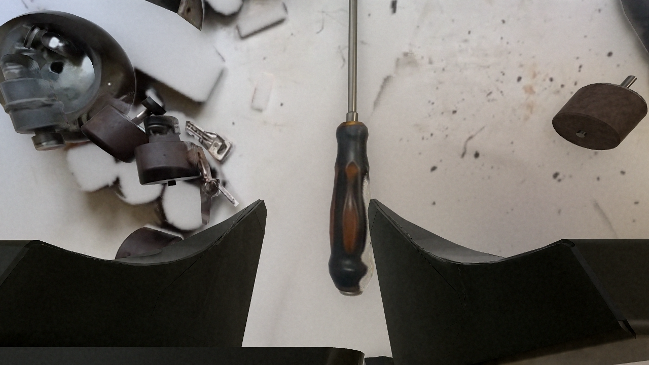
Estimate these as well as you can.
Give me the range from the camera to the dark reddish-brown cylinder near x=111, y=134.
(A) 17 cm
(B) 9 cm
(A) 17 cm

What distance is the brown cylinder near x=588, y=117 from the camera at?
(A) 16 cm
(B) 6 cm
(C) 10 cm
(A) 16 cm

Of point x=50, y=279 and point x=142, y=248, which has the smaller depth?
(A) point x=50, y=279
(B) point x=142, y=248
(A) point x=50, y=279

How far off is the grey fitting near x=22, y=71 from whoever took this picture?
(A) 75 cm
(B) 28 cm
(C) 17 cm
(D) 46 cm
(C) 17 cm

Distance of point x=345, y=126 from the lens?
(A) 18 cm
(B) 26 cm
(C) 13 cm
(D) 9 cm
(A) 18 cm

